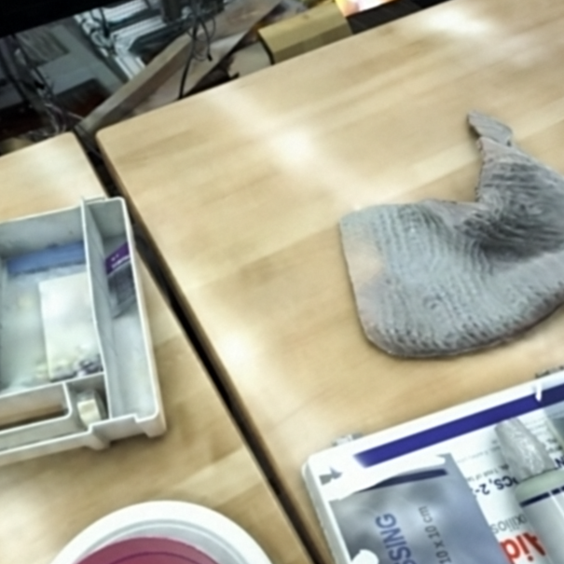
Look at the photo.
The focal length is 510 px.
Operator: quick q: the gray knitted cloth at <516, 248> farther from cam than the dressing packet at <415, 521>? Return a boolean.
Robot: true
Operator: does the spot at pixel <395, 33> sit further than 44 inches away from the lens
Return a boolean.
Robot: false
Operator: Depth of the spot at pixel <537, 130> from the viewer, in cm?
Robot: ~53.0 centimetres
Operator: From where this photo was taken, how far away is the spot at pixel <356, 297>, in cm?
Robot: ~40.8 centimetres
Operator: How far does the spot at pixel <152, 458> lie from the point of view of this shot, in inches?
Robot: ~13.2 inches
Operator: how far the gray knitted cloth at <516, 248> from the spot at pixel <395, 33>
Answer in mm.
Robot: ~340 millimetres
